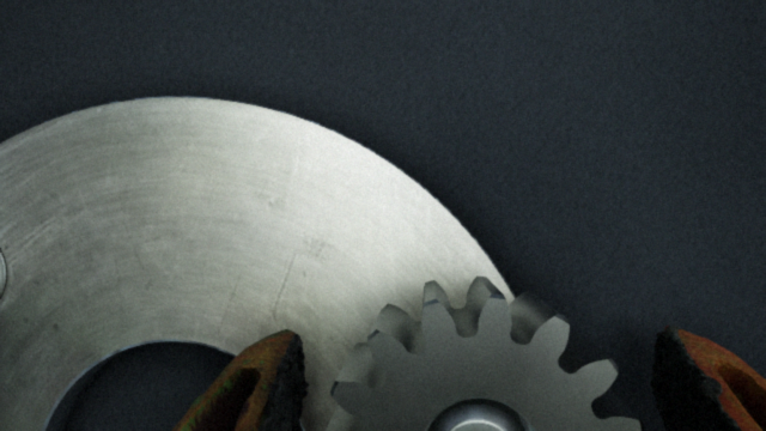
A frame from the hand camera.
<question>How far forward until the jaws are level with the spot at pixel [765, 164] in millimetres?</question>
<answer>31 millimetres</answer>
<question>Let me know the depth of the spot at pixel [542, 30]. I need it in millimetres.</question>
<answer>114 millimetres</answer>
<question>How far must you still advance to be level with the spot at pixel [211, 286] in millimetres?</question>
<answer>13 millimetres</answer>
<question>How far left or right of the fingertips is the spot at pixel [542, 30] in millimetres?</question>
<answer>Right: 11 millimetres</answer>
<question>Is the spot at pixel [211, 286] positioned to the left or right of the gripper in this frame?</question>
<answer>Left</answer>
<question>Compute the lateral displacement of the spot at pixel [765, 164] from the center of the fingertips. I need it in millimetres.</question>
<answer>Right: 51 millimetres</answer>
